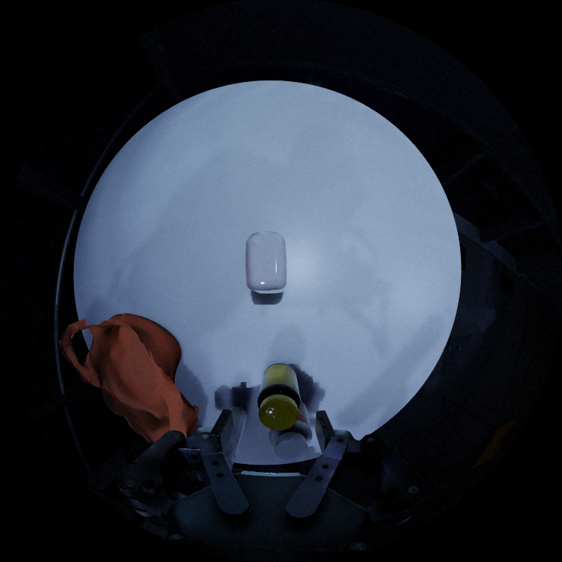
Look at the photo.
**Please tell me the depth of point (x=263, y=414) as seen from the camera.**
162 mm

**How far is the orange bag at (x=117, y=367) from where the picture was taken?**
249 mm

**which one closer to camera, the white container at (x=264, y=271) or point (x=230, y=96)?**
the white container at (x=264, y=271)

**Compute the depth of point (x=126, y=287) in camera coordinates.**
283 mm

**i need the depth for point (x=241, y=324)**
278 mm

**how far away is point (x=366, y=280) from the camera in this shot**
282 mm

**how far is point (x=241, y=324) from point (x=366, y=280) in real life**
202 mm

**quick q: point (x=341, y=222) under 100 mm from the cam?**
no

